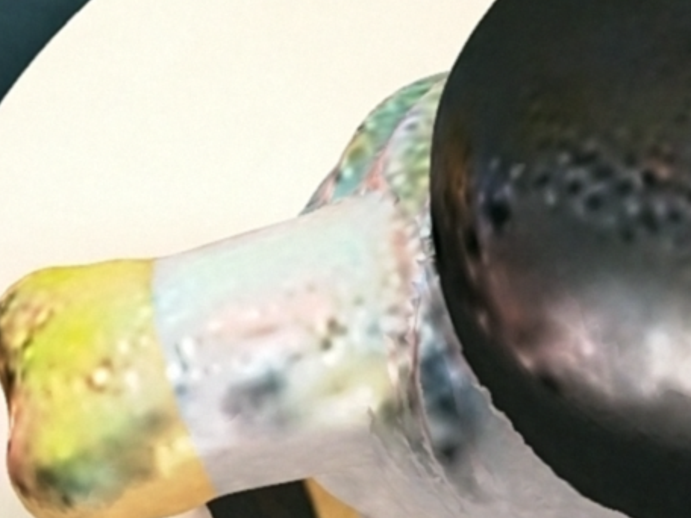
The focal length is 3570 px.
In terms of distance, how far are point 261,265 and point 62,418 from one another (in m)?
0.032

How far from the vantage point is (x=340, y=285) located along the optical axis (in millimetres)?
453

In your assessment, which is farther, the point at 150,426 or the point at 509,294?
the point at 150,426

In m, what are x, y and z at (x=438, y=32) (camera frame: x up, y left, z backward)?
(0.035, -0.014, -0.554)

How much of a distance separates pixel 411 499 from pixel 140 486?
0.115ft

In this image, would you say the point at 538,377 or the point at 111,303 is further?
the point at 111,303

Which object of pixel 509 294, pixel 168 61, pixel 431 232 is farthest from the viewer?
pixel 168 61

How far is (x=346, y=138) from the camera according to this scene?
21.63 inches

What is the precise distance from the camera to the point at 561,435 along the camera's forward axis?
0.425m

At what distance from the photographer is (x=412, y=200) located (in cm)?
45.8

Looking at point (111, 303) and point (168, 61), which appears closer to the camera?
point (111, 303)

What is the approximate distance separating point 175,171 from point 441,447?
0.110 meters

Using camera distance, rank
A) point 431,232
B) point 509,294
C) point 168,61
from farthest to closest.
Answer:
point 168,61
point 431,232
point 509,294

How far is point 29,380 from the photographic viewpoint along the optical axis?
46.0cm

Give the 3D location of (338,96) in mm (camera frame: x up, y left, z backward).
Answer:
(25, 1, -550)

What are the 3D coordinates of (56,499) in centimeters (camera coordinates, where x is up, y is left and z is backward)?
(-3.1, 3.7, -45.8)

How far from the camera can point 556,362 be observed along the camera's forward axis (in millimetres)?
417

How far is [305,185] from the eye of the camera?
54.7 centimetres

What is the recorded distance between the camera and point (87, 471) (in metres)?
0.456

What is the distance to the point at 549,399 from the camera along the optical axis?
0.422 meters

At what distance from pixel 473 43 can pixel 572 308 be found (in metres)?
0.040

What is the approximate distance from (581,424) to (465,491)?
3.1 cm

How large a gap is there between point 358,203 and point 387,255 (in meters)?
0.012
